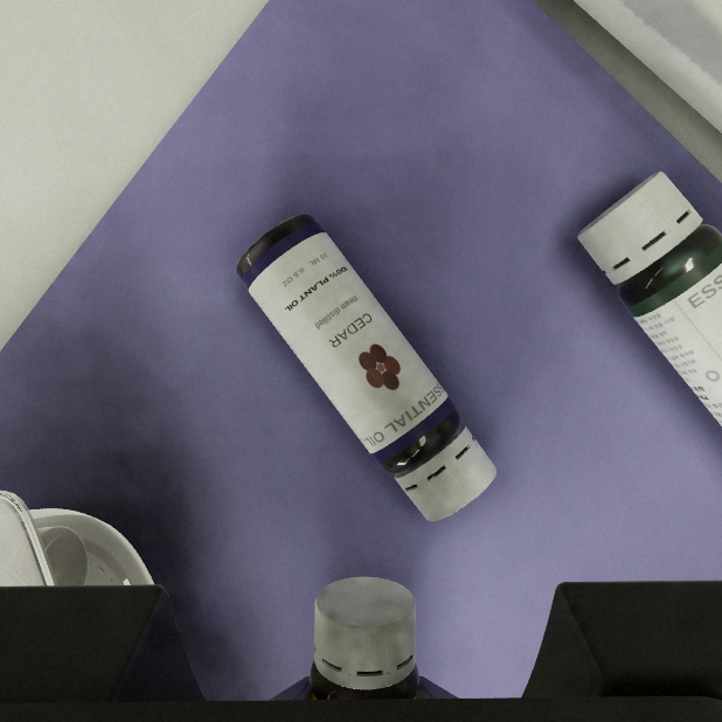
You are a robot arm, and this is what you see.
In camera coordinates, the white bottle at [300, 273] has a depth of 15.0 centimeters.
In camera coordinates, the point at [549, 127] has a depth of 15.6 centimeters.
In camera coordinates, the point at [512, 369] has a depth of 16.6 centimeters.
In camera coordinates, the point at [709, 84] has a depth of 13.4 centimeters.
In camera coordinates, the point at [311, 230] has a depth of 15.4 centimeters.
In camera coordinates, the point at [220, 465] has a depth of 18.6 centimeters.
